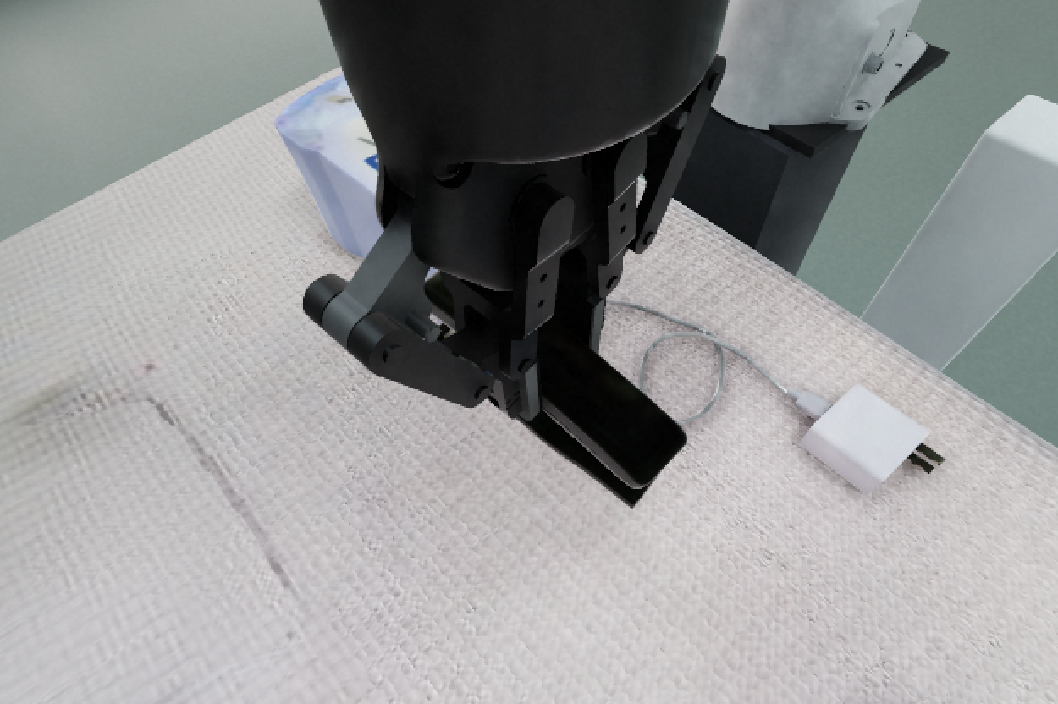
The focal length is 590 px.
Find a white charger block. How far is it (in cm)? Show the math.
Location: (859, 430)
Endpoints: (848, 482), (901, 413)
Size in the image = sqrt((901 - 848)^2 + (482 - 413)^2) = 87 px
True size: about 5.3 cm
Distance = focal length * true size / size in the image = 590 * 5.3 / 87 = 35.9 cm
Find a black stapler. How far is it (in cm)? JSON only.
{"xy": [595, 420], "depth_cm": 20.8}
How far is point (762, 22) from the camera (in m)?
0.49
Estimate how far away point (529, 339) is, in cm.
17.6
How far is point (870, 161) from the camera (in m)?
1.59
